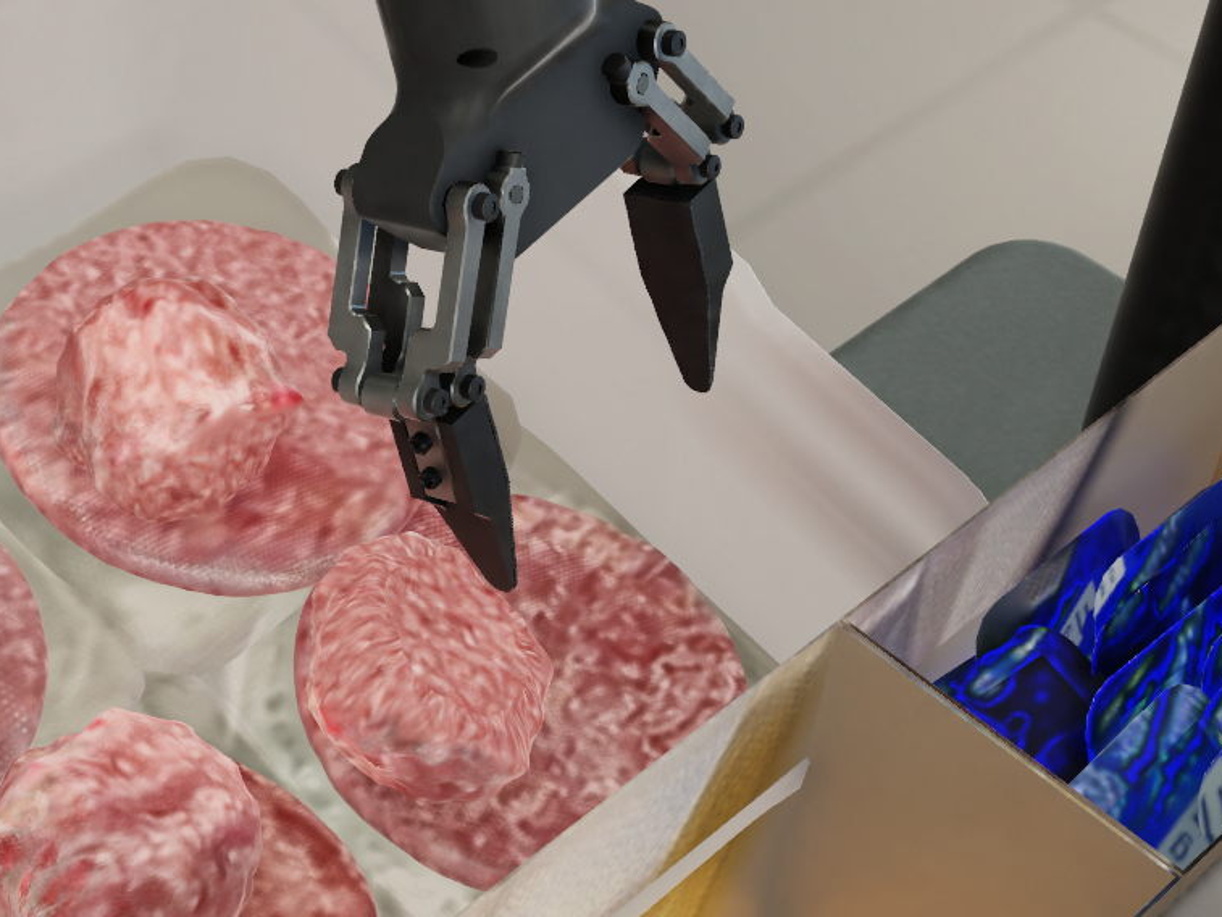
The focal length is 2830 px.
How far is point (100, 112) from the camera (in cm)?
99.1
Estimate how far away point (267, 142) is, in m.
0.98
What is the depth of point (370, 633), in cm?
78.9
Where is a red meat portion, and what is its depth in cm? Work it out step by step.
Location: (449, 725)
Edge pixels: (327, 573), (518, 777)
Size in the image = √((518 - 327)² + (777 - 573)²) = 279 px
True size ≈ 8.0 cm
Distance from the camera = focal length · true size / size in the image = 2830 · 8.0 / 279 = 81.1 cm
